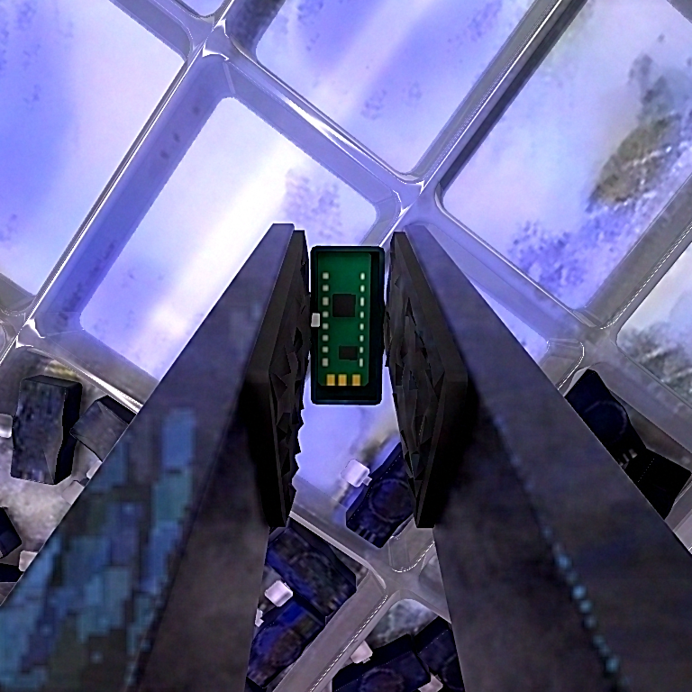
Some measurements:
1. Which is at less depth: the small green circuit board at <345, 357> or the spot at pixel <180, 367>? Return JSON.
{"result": "spot at pixel <180, 367>"}
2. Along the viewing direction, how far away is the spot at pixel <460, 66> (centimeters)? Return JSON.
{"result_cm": 11.8}
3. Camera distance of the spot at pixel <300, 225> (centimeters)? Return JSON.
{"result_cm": 12.3}
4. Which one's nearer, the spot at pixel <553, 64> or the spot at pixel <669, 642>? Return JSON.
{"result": "spot at pixel <669, 642>"}
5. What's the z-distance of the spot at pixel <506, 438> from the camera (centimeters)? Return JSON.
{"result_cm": 2.8}
